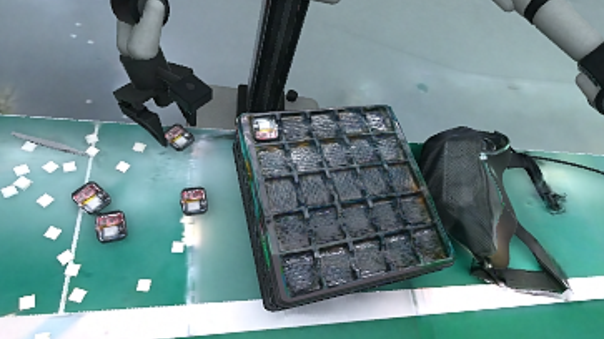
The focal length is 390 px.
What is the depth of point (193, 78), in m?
0.53
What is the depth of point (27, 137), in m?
0.58
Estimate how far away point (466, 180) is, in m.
0.68
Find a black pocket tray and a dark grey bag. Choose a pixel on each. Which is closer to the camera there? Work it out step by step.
Black pocket tray: at (366, 200), depth ~ 56.7 cm
Dark grey bag: at (480, 155), depth ~ 69.3 cm
Compare the depths: 56.7 < 69.3
Closer to the camera: black pocket tray
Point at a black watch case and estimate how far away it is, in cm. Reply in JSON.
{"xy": [97, 198], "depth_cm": 56.7}
